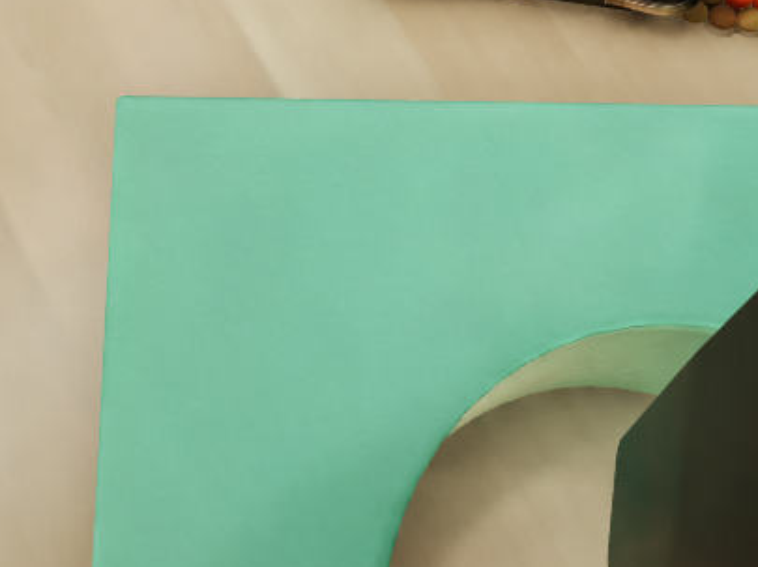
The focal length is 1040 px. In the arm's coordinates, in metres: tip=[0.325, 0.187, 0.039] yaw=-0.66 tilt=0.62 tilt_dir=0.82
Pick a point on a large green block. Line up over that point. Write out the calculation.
Large green block: pixel (382, 276)
Spot straight below the gripper: (274, 547)
Error right in the image ≈ 0.014 m
Error up in the image ≈ 0.035 m
Image right, in the arm's axes = (cos(yaw), sin(yaw)) = (cos(-0.66), sin(-0.66)) = (0.790, -0.613)
Image up, in the arm's axes = (-sin(yaw), cos(yaw)) = (0.613, 0.790)
Move = error right * image right + error up * image up = 0.014 * (0.790, -0.613) + 0.035 * (0.613, 0.790) = (0.033, 0.019) m
New position = tip + move = (0.325, 0.187) + (0.033, 0.019) = (0.358, 0.206) m
Length of the move = sqrt(0.033^2 + 0.019^2) = 0.038 m
Lined up before moving (within 0.02 m)? 0.038 >= 0.02, so no
